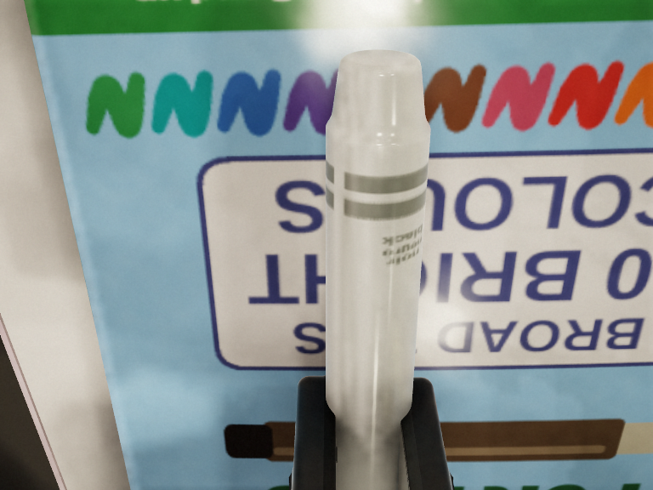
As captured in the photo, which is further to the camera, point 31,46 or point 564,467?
point 564,467

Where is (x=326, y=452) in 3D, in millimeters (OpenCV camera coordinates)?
(0, 32, 112)

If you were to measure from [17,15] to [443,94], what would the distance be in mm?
82

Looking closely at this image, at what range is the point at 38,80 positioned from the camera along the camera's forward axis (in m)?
0.147

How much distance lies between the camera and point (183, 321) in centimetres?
15.4

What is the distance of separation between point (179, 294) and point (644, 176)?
0.093 metres

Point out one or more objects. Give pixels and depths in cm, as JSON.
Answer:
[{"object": "felt pen", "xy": [363, 265], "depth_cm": 10.3}]

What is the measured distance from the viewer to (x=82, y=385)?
0.616 ft

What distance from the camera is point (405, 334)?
0.364ft

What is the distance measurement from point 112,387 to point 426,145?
100mm

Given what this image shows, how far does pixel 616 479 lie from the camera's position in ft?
0.582

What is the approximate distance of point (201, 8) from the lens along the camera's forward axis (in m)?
0.121

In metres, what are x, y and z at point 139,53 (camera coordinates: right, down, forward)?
(-0.032, -0.032, 0.125)

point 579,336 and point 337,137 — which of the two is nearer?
point 337,137

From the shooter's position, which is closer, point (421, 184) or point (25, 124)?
point (421, 184)

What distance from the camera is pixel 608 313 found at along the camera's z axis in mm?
152

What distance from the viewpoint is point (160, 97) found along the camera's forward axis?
5.08 inches

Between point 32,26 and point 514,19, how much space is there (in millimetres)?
80
